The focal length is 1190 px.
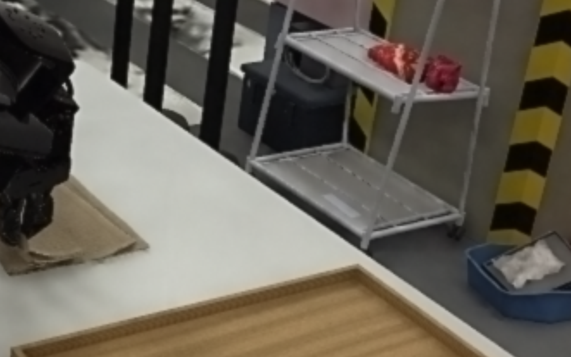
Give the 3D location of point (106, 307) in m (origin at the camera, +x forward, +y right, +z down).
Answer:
(1.412, -0.214, 0.155)

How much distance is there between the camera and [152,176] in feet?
5.779

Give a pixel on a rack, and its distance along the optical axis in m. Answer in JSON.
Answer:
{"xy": [378, 204], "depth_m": 3.271}

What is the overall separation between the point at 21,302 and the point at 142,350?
173 millimetres

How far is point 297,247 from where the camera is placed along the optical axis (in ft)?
5.328

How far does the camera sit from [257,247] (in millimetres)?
1608

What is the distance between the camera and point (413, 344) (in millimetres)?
1428

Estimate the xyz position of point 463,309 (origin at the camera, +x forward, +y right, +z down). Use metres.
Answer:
(3.192, 0.461, 0.344)

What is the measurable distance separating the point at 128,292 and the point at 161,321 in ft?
0.319

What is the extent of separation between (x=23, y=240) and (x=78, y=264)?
0.300 ft

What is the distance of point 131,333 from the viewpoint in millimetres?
1353

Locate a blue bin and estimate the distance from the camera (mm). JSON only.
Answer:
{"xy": [508, 304], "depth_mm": 3158}

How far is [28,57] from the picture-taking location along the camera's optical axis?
45.17 inches

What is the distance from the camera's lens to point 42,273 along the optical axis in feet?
4.799

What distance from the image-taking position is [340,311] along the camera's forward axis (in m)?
1.472
